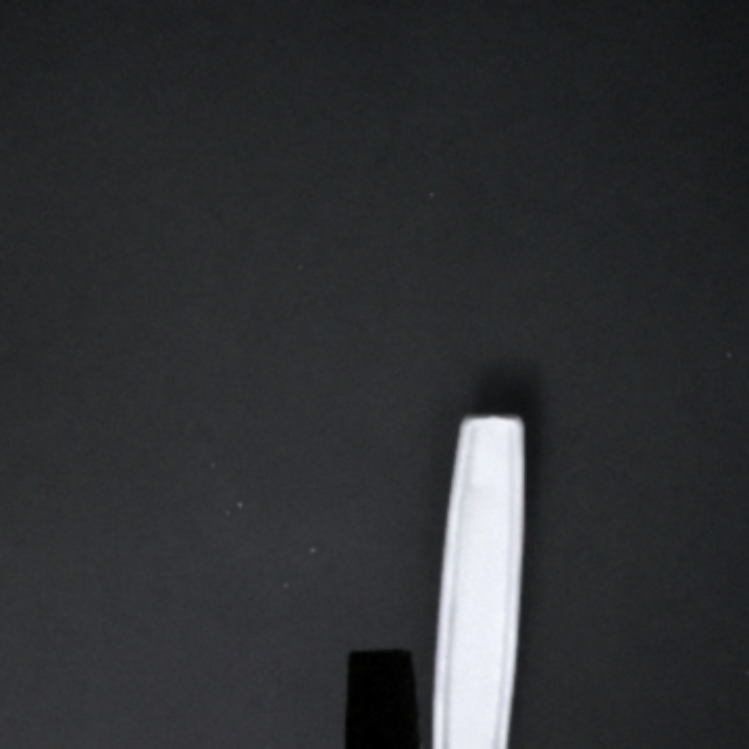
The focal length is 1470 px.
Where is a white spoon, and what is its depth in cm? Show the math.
Location: (483, 602)
Edges: (441, 579), (520, 584)
Span in the image = sqrt((520 - 441)^2 + (584 - 579)^2) = 79 px
Real span: about 1.2 cm
Distance from the camera = focal length * real span / span in the image = 1470 * 1.2 / 79 = 22.3 cm
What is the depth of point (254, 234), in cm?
21.0
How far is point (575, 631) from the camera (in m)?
0.236
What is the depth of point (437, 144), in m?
0.206
